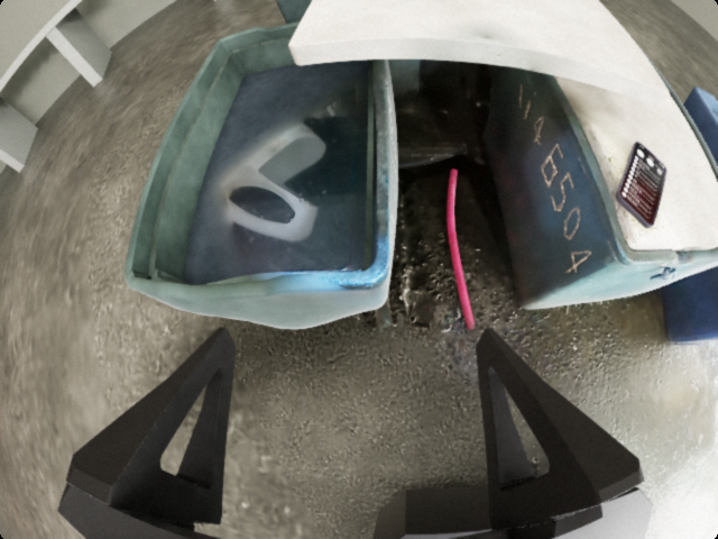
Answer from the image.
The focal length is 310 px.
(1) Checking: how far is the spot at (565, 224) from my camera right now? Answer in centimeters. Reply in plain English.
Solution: Its depth is about 40.3cm.
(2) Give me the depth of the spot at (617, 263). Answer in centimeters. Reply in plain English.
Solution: Approximately 29.2cm.
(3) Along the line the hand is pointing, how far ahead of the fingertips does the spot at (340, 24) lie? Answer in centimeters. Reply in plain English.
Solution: Looks like 39.3cm.
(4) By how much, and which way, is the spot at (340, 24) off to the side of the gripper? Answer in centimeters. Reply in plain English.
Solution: Should be 2.3cm left.
